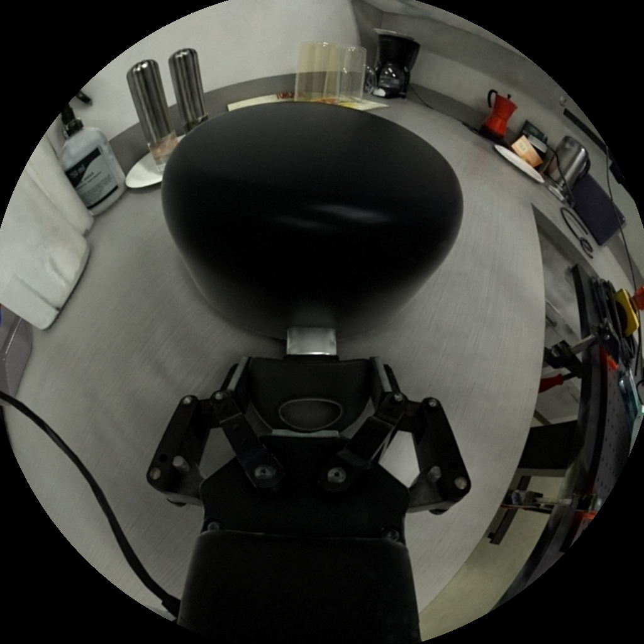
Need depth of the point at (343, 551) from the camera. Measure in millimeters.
about 35 mm
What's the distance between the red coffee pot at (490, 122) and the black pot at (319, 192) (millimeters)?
about 1091 mm
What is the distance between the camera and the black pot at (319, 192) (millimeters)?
about 83 mm
